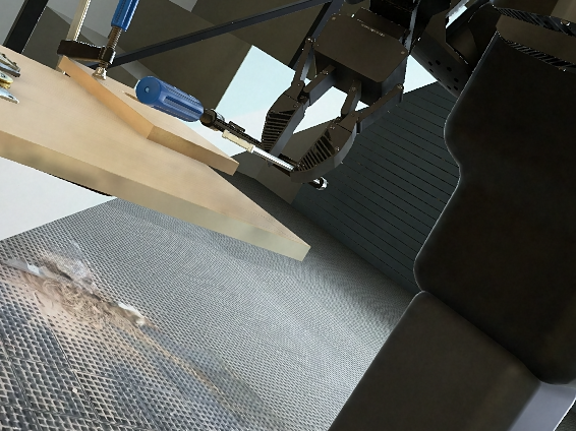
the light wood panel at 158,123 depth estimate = 0.780 meters
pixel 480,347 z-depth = 0.794 meters
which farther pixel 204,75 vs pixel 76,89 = Pixel 204,75
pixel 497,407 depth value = 0.767 meters
